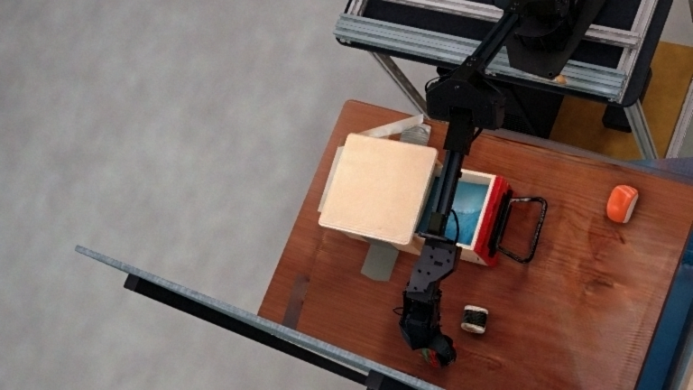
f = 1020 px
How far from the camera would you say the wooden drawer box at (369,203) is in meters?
Around 1.54 metres.
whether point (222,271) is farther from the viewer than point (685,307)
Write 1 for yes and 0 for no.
1
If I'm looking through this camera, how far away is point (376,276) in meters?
Roughly 1.61 metres from the viewpoint.
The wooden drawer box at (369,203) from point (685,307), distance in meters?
I get 0.53 metres.
